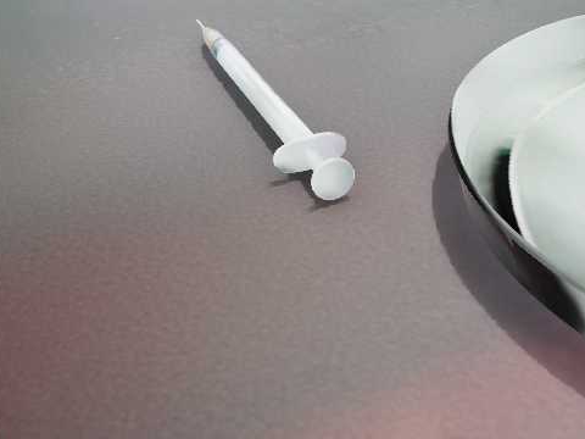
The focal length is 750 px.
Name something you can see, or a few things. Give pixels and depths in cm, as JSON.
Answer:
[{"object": "syringe", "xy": [336, 184], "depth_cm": 15.8}]

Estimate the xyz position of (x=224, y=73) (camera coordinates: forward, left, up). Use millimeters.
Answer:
(224, 20, 43)

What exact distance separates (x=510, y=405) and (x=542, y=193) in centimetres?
5.6

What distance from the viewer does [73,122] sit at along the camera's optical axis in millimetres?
206

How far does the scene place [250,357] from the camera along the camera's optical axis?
0.408 ft

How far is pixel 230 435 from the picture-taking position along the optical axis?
111 mm

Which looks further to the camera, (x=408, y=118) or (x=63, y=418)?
(x=408, y=118)

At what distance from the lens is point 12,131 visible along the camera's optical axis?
20.5 cm

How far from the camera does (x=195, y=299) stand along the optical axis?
0.138 meters

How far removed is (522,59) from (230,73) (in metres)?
0.079

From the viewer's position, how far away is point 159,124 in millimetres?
199

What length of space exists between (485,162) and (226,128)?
6.8 cm

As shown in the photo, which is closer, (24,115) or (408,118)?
(408,118)

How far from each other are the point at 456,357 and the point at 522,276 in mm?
20

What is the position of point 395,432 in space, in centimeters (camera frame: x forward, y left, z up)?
(10.9, -1.5, -3.1)

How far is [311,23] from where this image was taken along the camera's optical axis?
25.2 cm

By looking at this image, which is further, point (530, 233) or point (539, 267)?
point (530, 233)

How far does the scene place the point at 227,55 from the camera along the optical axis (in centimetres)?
21.6
